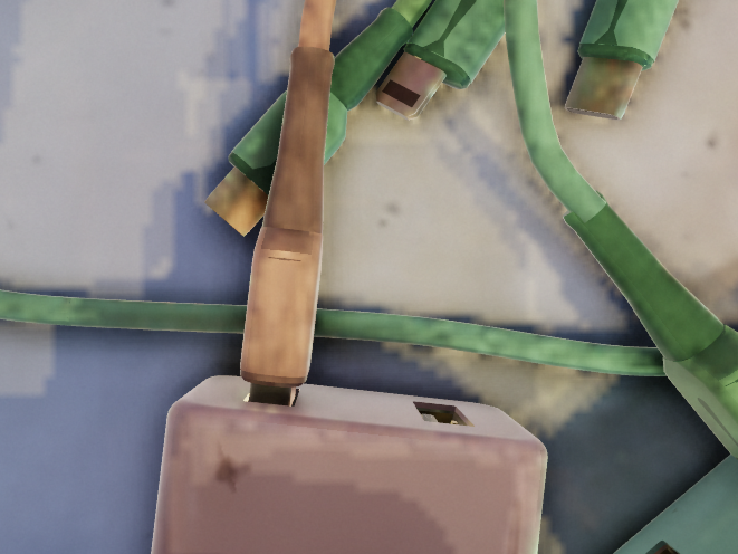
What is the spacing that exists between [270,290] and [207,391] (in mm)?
14

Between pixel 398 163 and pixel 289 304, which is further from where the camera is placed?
pixel 398 163

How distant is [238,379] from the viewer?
0.308 feet

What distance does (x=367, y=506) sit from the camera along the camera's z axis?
7.2 centimetres

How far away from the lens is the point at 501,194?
10.0 cm

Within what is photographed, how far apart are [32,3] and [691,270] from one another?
0.314ft

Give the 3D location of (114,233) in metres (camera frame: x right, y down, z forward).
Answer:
(-0.034, -0.006, 0.097)

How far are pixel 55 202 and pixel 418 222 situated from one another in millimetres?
49

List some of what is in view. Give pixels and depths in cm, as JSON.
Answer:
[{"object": "pink plug", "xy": [309, 470], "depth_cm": 7.2}, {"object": "green charging cable", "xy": [381, 331], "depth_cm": 9.6}]

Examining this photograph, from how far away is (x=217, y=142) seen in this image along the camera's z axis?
3.86 inches

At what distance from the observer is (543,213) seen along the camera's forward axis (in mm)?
100

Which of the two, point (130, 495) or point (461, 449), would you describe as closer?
point (461, 449)

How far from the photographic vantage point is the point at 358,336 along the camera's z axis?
9.6cm

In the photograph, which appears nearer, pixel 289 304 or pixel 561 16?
pixel 289 304

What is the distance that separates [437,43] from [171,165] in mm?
38

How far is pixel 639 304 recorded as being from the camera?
0.282ft

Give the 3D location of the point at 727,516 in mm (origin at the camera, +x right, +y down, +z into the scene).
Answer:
(43, 28, 89)

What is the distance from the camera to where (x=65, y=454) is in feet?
0.318
